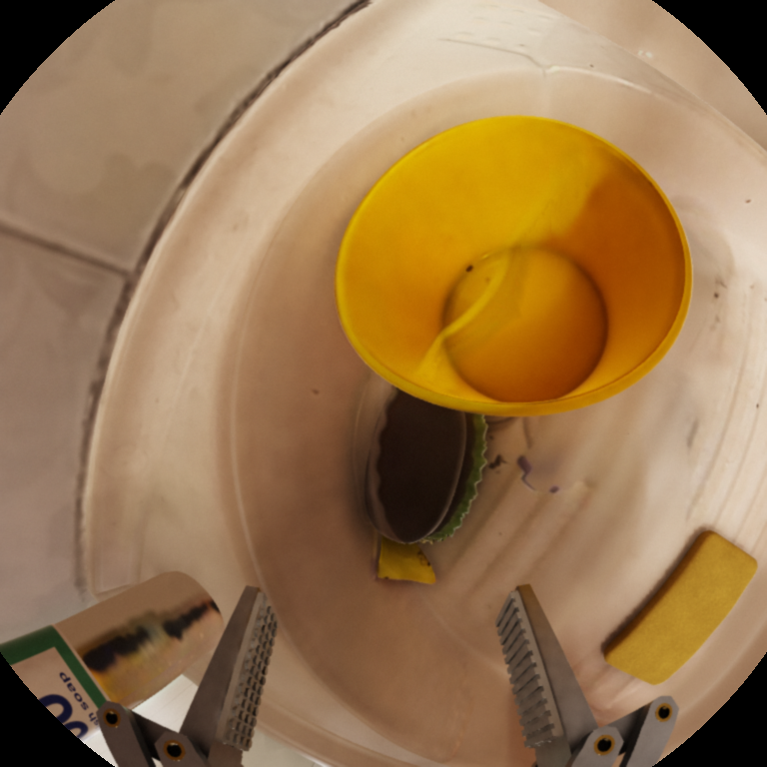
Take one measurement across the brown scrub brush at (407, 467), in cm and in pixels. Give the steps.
Physical size ~ 7.8 cm
Opposite edges: (367, 456), (476, 487)
Size in pixels = sqrt((476 - 367)**2 + (487 - 456)**2) = 113 px
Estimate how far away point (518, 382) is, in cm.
20.7
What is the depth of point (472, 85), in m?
0.119
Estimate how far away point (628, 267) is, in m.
0.135
